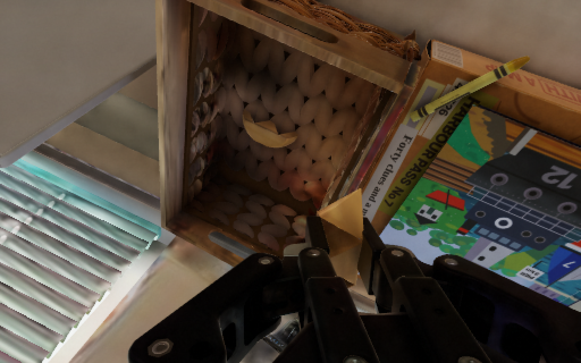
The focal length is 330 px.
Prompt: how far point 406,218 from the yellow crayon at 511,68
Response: I'd say 6.6in.

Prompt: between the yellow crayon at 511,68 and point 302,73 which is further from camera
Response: Point 302,73, it's more distant.

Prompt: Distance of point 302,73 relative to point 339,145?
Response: Best guess: 3.7in.

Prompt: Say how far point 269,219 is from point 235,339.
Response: I get 14.0in.

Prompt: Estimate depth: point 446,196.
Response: Around 12.4in.

